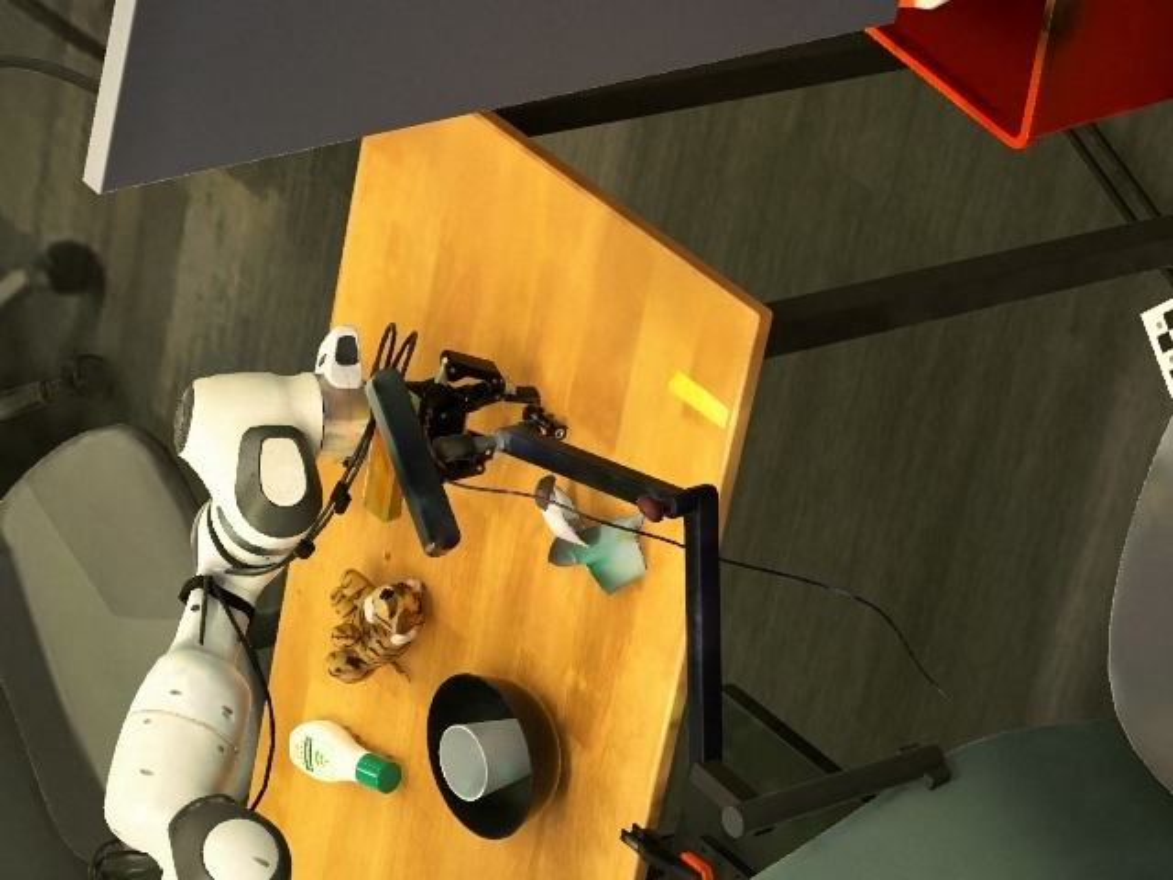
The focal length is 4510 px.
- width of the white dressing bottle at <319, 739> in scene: 0.05 m
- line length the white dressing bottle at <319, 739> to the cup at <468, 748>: 0.29 m
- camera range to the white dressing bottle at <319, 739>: 4.78 m
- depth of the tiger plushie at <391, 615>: 4.62 m
